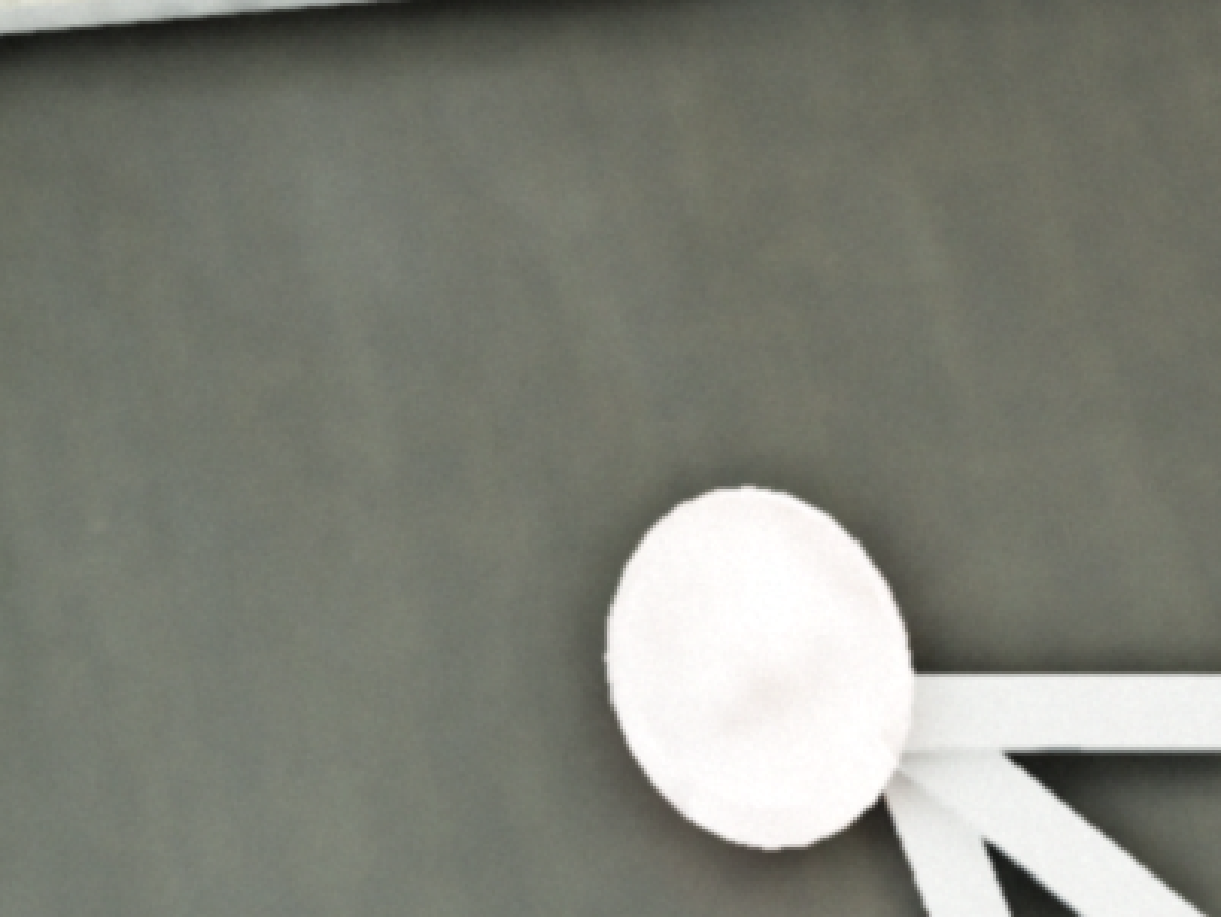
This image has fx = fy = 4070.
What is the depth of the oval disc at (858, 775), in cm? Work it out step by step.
True size ≈ 9.8 cm
Endpoints: (611, 681), (1183, 899)
Size in the image = sqrt((1183 - 611)^2 + (899 - 681)^2) = 612 px
Distance from the camera = focal length * true size / size in the image = 4070 * 9.8 / 612 = 65.2 cm
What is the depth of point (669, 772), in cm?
63.6
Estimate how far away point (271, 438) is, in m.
0.679
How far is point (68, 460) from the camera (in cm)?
68.0
